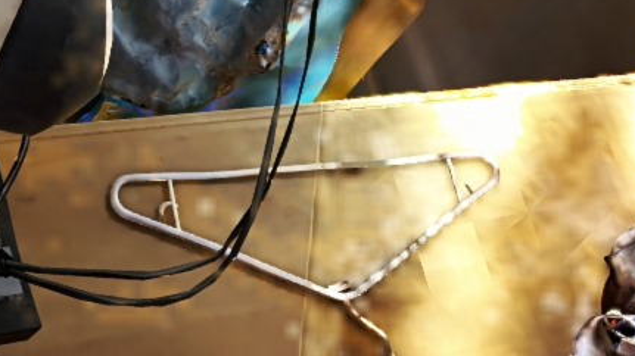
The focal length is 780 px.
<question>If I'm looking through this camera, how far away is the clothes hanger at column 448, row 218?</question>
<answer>823 millimetres</answer>
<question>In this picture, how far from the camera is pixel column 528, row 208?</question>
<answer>888 millimetres</answer>
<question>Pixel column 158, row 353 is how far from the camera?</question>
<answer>640 millimetres</answer>
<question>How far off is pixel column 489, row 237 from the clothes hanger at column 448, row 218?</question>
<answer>57 millimetres</answer>
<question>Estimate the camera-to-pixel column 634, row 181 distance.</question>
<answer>979 millimetres</answer>
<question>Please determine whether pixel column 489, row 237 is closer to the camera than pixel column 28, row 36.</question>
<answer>no</answer>
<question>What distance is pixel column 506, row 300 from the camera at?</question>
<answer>830 millimetres</answer>
